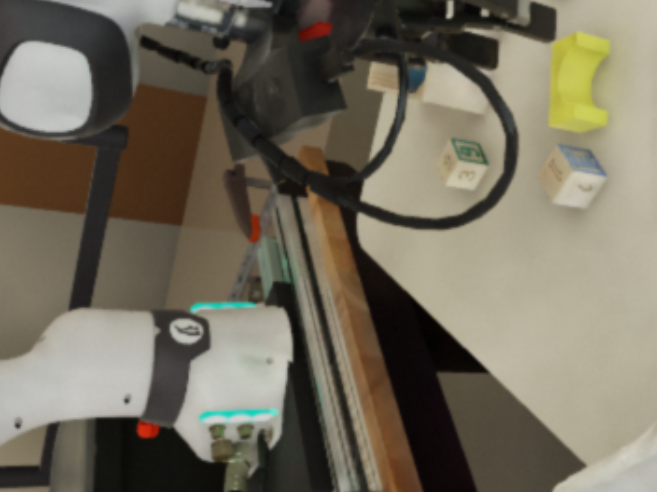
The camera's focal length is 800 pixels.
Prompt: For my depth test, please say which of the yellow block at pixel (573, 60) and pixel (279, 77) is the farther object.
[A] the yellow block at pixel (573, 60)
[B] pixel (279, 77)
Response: [A]

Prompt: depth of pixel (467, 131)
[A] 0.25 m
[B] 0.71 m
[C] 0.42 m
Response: [B]

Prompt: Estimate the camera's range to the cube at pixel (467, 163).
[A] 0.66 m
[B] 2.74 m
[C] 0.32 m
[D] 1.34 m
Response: [A]

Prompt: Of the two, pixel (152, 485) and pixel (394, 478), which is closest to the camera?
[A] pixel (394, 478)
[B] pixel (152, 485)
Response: [A]

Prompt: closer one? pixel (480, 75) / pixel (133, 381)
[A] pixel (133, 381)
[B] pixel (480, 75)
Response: [B]

